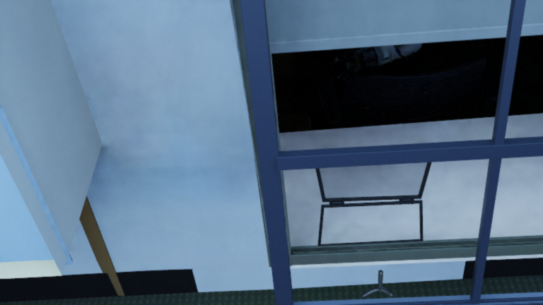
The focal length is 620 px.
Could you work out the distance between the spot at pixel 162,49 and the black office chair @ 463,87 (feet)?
about 3.2 feet
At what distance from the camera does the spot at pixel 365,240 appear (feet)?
about 5.0 feet
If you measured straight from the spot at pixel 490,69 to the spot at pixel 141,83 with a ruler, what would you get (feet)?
about 7.4 feet
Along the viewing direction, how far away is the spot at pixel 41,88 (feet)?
about 4.9 feet
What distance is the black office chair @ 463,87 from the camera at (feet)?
about 6.6 feet
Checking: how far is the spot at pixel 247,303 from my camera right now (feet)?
about 7.7 feet
